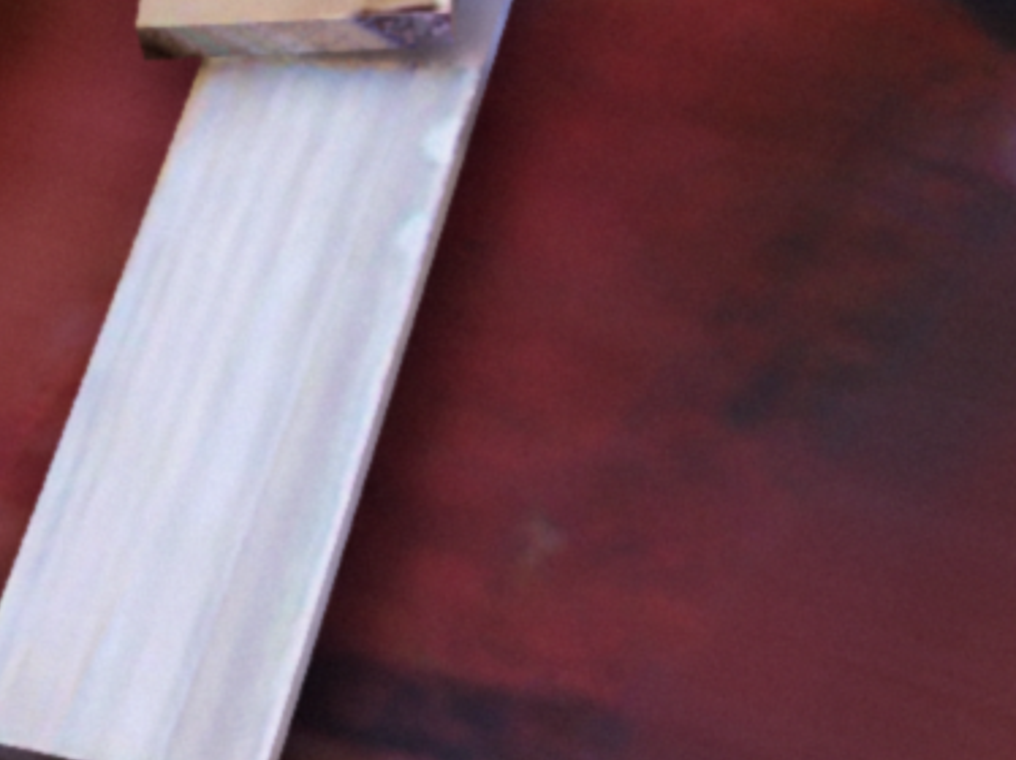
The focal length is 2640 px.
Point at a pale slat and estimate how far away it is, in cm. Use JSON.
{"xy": [167, 449], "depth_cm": 37.3}
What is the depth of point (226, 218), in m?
0.400
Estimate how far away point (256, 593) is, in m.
0.359
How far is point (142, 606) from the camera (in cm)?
35.7
